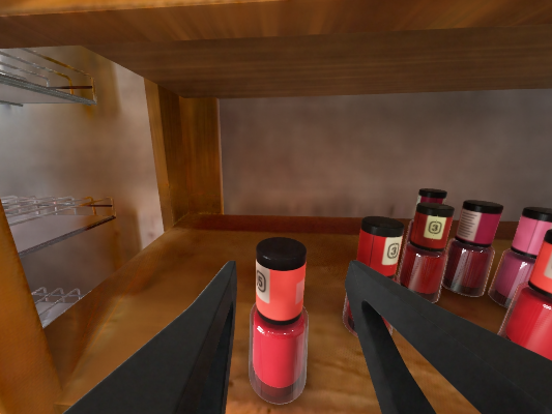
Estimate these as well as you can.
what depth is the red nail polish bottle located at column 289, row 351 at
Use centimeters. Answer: 9.6 centimeters from the camera.
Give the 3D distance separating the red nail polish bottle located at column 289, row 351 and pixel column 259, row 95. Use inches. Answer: The distance is about 13.6 inches.
